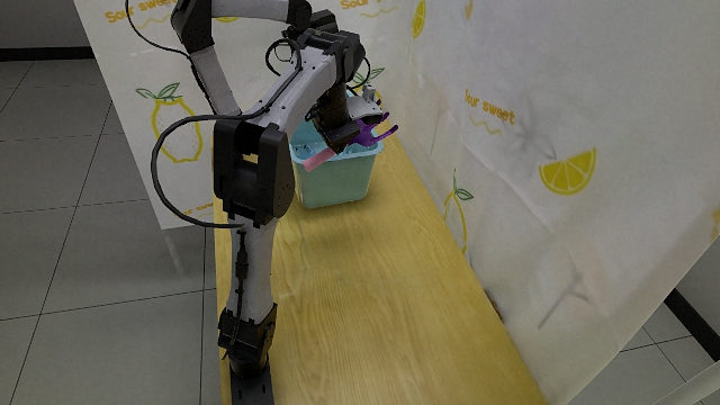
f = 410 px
[request] how far is the spot at (126, 330) from the spot at (239, 150) in real life
(in centimeters)
[reply] They're about 139 centimeters apart.
[request] Does the camera see the spot at (368, 304) from a shorter distance than the spot at (56, 214)? Answer yes or no.
[reply] yes
[request] Out of the spot at (624, 372) and the spot at (239, 150), which is closer in?
[reply] Should be the spot at (239, 150).
[request] Say whether the spot at (14, 402) is located less than 210 centimeters from the camera that shot this. Answer yes or no.
[reply] yes
